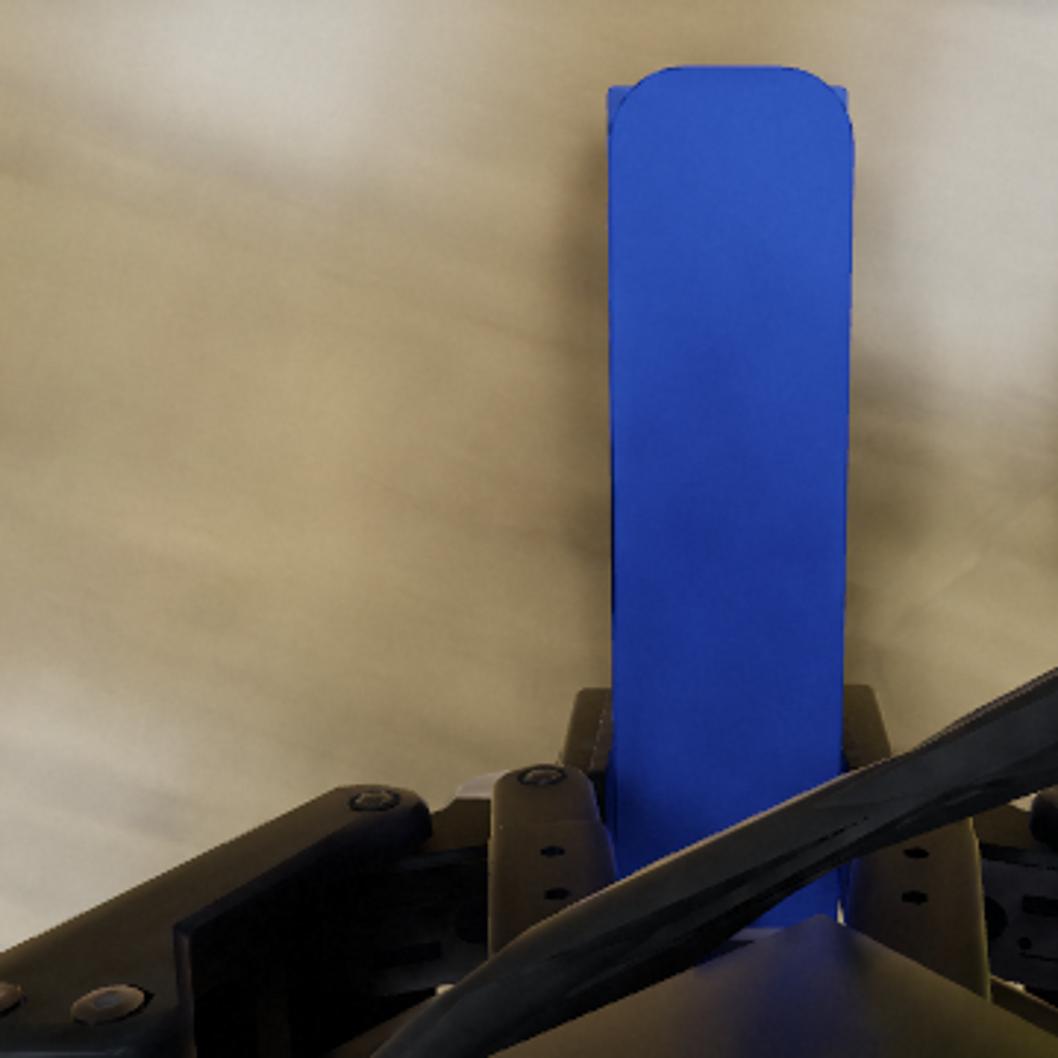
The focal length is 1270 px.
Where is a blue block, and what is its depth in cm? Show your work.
Location: (709, 427)
Endpoints: (611, 472), (846, 469)
Apparent size = √((846 − 611)² + (472 − 469)²) = 235 px
True size ≈ 2.8 cm
Distance = focal length × true size ÷ apparent size = 1270 × 2.8 ÷ 235 = 15.1 cm
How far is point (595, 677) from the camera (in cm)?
21.3
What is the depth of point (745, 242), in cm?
14.6
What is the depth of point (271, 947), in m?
0.124
